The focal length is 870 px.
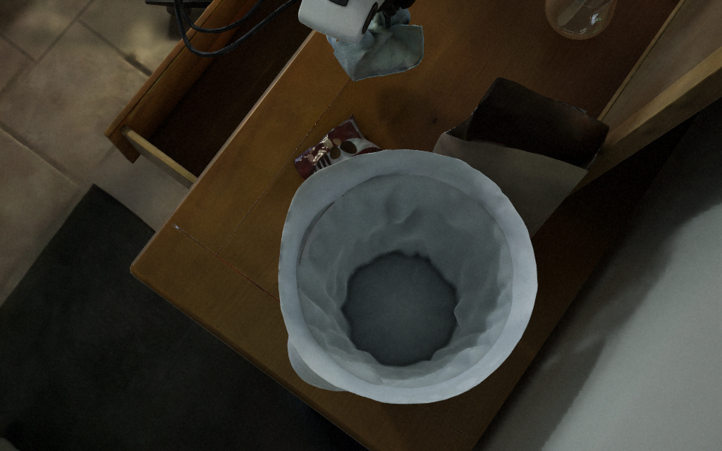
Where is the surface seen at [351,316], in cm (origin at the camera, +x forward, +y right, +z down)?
(110.1, -1.2, 11.5)

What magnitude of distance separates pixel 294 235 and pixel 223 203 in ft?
1.131

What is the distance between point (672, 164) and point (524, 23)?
28.3cm

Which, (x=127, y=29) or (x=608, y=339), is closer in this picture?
(x=608, y=339)

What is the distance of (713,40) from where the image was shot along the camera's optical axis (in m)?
0.757

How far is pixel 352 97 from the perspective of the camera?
3.847ft

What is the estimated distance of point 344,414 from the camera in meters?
1.092

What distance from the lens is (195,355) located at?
1966mm

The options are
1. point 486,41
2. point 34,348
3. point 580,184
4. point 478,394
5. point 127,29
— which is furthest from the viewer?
point 127,29

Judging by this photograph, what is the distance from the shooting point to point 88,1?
2.140m

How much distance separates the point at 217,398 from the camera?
6.388 ft

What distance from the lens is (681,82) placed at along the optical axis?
74.9 cm

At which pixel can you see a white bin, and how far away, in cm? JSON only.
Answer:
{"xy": [388, 316], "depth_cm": 110.1}

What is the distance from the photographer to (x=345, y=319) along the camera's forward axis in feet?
3.564

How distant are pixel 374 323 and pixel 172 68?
522mm

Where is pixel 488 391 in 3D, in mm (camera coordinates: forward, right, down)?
(1097, 161, 210)

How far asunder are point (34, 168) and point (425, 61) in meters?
1.234

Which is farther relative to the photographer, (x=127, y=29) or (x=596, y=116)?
(x=127, y=29)
